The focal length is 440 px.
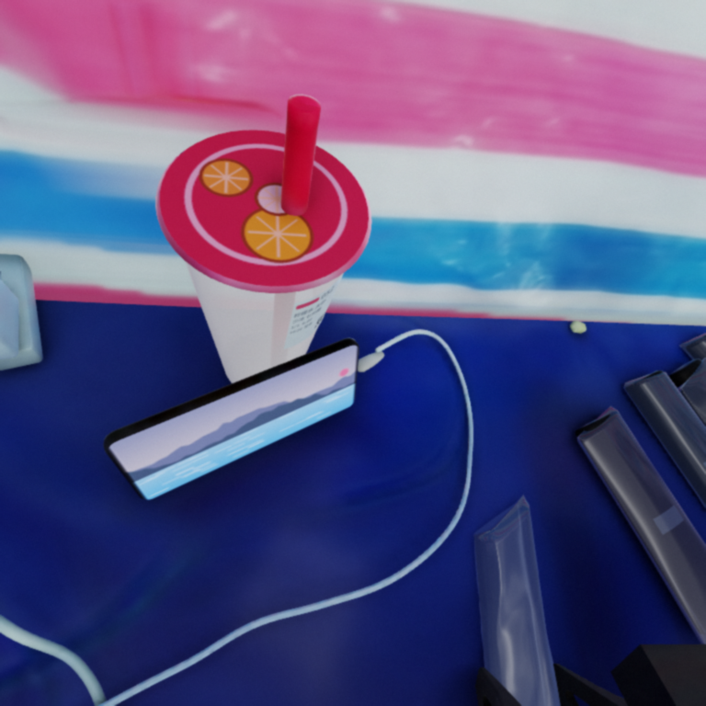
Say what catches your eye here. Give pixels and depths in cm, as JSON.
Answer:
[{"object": "white cable", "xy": [290, 614], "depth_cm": 24.1}, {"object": "clear plastic sleeve", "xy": [506, 569], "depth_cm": 29.4}, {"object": "cup", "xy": [261, 231], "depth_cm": 18.8}]

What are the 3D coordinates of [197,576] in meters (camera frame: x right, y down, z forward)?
(-0.099, 0.142, 0.279)

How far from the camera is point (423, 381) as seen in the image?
1.215 feet

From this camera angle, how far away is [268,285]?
17.6cm

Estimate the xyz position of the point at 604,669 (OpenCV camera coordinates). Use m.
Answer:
(0.175, 0.221, 0.307)

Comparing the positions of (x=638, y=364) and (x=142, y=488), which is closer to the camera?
(x=142, y=488)

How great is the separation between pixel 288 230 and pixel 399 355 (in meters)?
0.205

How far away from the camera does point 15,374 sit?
1.001 feet

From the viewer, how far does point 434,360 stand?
1.250ft

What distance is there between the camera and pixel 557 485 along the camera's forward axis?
35.7cm

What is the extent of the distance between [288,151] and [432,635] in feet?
0.994

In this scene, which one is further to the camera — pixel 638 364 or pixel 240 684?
pixel 638 364

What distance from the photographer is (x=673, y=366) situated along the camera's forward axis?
43.7 cm

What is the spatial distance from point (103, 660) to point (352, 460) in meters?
0.189

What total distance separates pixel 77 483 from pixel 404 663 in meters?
0.241

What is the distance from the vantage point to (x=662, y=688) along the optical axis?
16.6 centimetres

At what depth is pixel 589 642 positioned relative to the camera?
1.025 ft

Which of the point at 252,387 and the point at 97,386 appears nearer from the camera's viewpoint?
the point at 252,387
